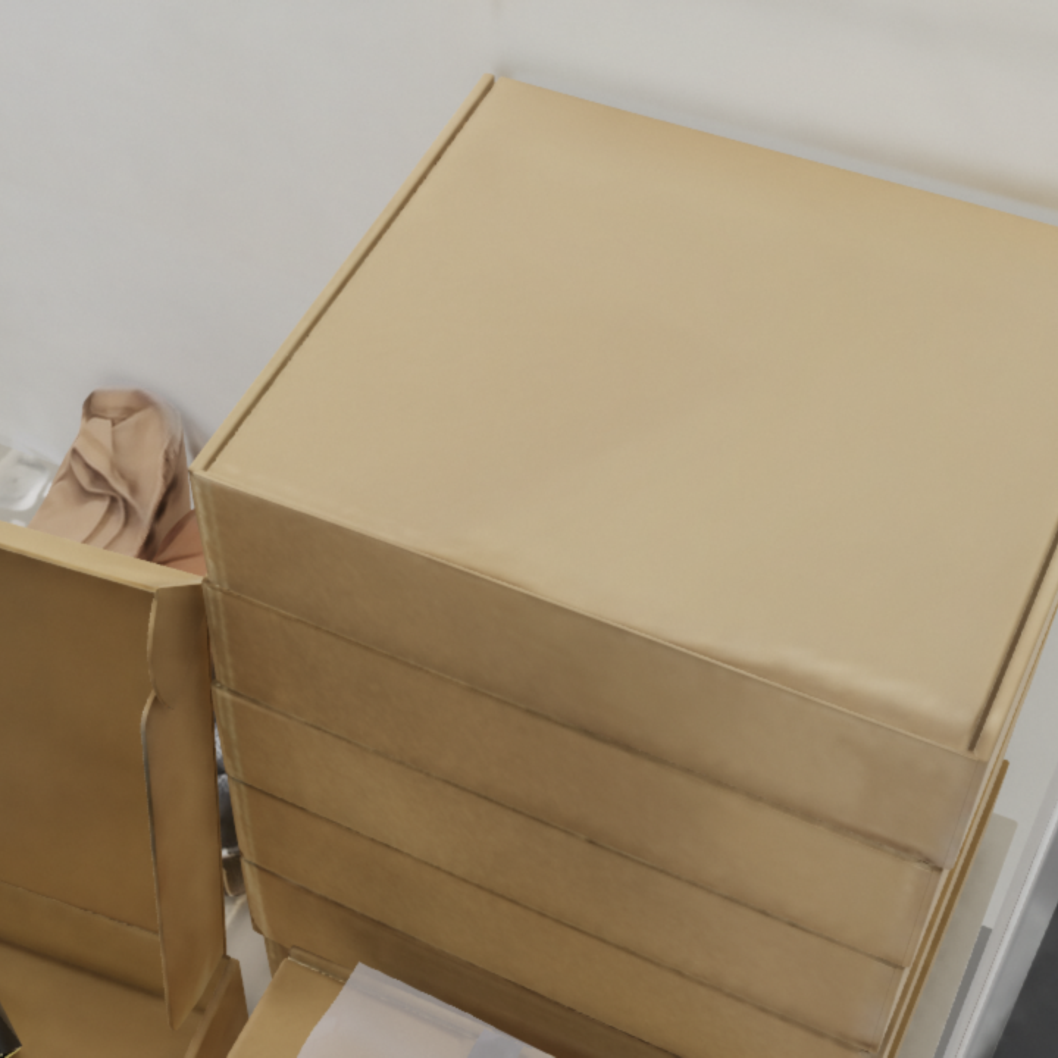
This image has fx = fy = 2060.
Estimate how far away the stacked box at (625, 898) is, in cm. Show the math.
True span ≈ 37.0 cm
Opposite edges: (217, 730), (894, 1009)
Apparent span = √((894 - 217)² + (1009 - 730)²) = 732 px
Depth = focal length · true span / apparent span = 2060 · 37.0 / 732 = 104.1 cm
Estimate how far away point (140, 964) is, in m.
1.33
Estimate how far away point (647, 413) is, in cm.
95.7
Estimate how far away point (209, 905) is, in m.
1.22
